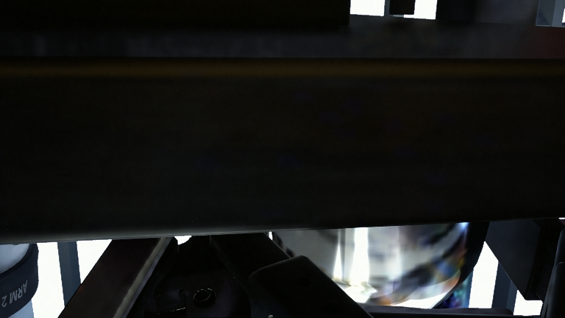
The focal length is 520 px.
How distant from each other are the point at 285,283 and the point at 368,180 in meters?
0.051

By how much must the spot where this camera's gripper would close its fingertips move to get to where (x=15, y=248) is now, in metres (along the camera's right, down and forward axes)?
(-0.223, 0.055, 0.201)

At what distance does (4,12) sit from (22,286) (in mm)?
326

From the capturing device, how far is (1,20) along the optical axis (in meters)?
0.116

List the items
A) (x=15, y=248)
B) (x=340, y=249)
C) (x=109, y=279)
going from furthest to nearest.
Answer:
(x=15, y=248), (x=340, y=249), (x=109, y=279)

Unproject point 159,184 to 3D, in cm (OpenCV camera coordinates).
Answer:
(-1.1, 0.2, 4.5)

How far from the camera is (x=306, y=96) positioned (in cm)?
4.5

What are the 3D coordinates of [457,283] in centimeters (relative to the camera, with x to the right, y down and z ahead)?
(4.7, 3.3, 13.8)

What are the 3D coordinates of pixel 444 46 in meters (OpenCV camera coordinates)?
(0.019, -0.013, 0.062)

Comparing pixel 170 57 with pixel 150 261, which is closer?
pixel 170 57

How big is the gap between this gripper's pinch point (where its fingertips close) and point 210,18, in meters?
0.081

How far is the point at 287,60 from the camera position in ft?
0.147

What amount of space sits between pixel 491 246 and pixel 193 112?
13.7cm

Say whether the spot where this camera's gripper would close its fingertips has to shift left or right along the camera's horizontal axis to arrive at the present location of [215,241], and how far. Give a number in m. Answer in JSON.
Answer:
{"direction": "left", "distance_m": 0.045}

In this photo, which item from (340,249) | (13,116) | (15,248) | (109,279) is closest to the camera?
(13,116)

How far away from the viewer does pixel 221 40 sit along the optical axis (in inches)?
2.54

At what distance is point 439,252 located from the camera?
4.95 inches

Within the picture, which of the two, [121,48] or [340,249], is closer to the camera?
[121,48]

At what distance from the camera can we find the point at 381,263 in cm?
12.2

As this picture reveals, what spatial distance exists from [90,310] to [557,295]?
0.270ft

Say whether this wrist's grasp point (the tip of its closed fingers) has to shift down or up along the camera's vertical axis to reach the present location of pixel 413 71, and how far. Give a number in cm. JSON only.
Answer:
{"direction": "up", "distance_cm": 1.7}

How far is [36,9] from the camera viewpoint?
4.57 inches

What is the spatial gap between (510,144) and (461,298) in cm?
21.0

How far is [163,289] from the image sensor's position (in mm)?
113

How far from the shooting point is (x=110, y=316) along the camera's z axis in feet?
0.283

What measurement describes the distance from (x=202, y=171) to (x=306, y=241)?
0.276 ft

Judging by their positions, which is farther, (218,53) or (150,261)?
(150,261)
